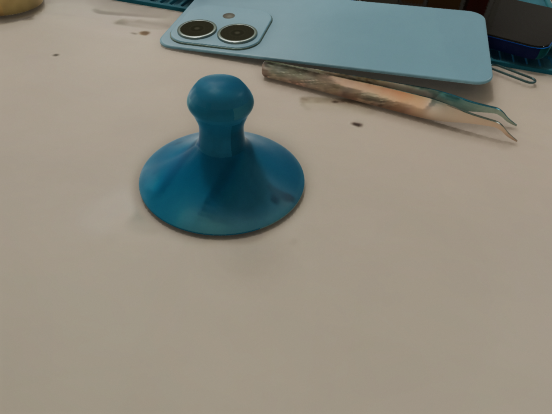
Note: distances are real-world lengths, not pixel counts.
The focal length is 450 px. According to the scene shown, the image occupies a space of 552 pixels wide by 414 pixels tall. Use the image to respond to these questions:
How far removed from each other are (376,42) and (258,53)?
60mm

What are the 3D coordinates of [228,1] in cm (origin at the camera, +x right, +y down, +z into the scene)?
(-2.8, -12.0, 26.0)

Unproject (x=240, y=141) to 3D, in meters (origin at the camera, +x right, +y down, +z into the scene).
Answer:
(-0.011, -0.021, 0.139)

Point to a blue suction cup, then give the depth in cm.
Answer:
[243, 179], 13.9 cm

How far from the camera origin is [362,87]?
0.631ft

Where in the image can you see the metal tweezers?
[396,94]

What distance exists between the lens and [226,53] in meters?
0.220

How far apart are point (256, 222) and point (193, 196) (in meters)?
0.021

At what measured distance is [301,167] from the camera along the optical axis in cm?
15.8

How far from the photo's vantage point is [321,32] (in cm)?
23.3

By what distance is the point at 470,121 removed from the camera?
18.1cm

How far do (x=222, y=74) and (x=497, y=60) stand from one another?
0.554 feet

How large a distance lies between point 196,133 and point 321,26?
0.367 feet

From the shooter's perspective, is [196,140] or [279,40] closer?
[196,140]

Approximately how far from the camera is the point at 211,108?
0.125m

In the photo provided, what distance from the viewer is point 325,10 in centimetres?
25.1

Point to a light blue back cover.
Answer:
(390,36)

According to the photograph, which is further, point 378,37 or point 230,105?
point 378,37

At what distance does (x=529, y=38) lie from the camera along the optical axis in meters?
0.230

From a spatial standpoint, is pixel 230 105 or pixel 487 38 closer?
pixel 230 105
